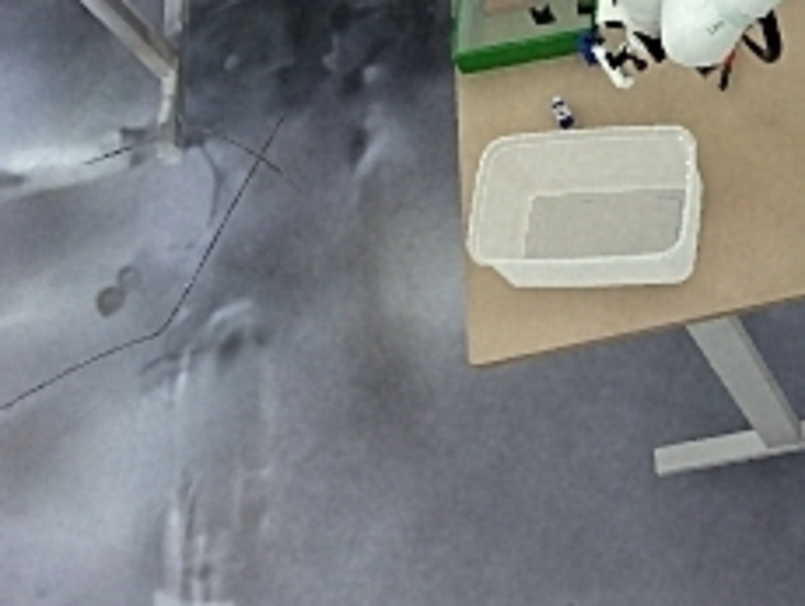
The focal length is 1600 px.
Please, the length of the white storage bin @ (554, 211), in feet? Format: JSON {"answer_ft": 1.1}
How wide is the white storage bin @ (554, 211), in feet? Format: JSON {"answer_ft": 0.7}
